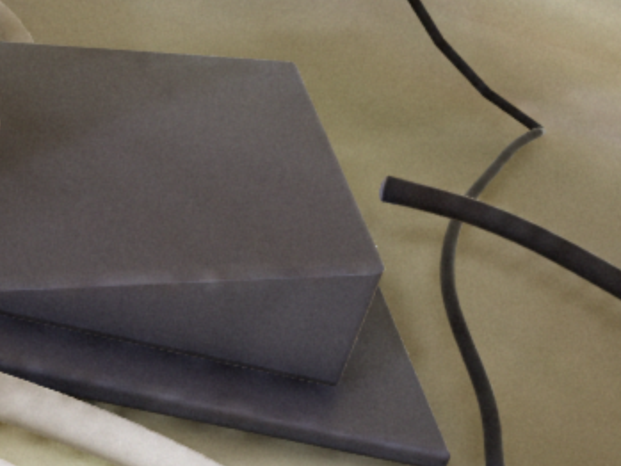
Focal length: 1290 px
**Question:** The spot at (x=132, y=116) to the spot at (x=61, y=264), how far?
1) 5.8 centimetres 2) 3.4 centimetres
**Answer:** 1

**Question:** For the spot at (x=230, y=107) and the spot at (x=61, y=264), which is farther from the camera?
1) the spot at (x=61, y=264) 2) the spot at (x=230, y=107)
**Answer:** 2

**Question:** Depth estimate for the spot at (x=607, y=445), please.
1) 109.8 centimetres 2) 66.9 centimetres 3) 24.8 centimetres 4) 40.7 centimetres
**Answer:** 3

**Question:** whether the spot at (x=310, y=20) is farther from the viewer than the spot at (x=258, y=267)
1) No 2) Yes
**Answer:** 2

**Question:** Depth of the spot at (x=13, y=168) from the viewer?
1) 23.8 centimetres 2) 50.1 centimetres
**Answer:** 1

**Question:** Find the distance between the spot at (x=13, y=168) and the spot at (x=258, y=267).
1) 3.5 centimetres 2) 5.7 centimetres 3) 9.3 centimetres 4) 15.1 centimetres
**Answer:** 2

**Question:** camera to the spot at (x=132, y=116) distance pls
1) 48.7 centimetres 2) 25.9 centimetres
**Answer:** 2

